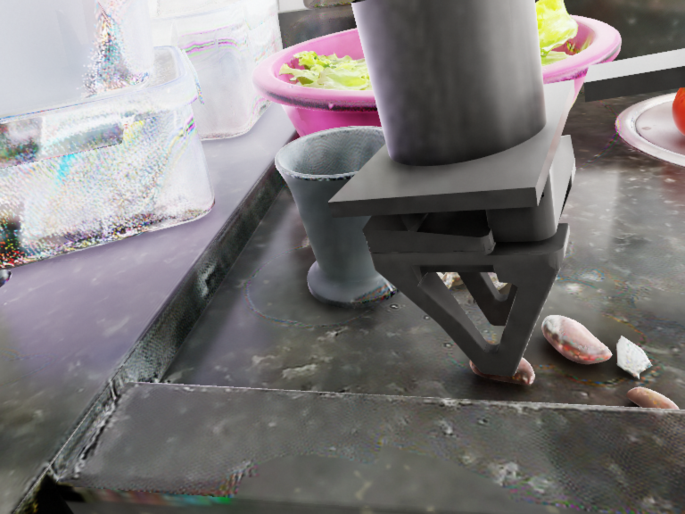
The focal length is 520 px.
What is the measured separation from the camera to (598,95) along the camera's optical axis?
157 millimetres

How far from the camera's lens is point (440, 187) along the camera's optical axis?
0.511 feet

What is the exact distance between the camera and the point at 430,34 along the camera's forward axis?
15.1 cm

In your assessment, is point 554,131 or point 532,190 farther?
point 554,131

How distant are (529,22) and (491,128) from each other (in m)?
0.033

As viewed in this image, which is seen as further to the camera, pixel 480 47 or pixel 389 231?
pixel 389 231

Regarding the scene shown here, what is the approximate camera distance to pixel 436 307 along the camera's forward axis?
0.669ft

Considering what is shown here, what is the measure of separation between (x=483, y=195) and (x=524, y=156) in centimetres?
2.4

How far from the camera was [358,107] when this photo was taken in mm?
352

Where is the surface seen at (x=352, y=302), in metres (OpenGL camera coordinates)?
(0.006, -0.027, -0.303)

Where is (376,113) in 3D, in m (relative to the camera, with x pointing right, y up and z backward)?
(0.024, 0.102, -0.371)

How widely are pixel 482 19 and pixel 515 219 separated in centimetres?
6.0

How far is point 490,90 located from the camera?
15.8cm

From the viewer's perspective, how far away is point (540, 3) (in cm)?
47.1

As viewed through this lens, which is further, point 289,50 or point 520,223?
point 289,50

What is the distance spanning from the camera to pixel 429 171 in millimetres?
170

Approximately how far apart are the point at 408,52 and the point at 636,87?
67 mm
